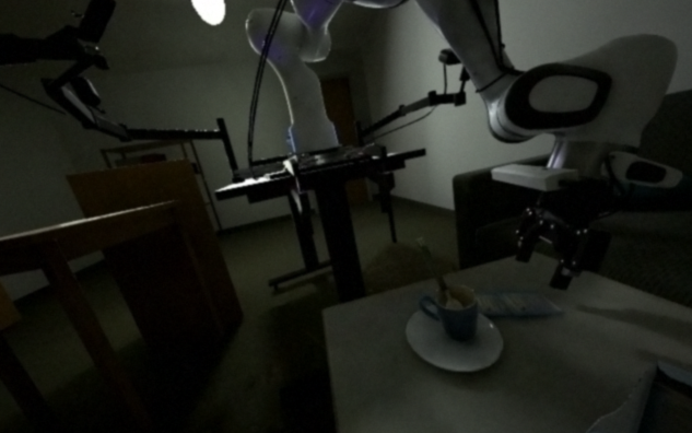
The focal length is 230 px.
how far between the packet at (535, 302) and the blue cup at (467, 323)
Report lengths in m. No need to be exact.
0.18 m
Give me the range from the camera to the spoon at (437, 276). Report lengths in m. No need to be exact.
0.39 m
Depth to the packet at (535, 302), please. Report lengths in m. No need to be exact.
0.41 m
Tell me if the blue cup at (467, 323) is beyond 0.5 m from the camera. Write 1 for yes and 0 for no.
0
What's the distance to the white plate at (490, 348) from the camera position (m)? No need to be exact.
0.34 m
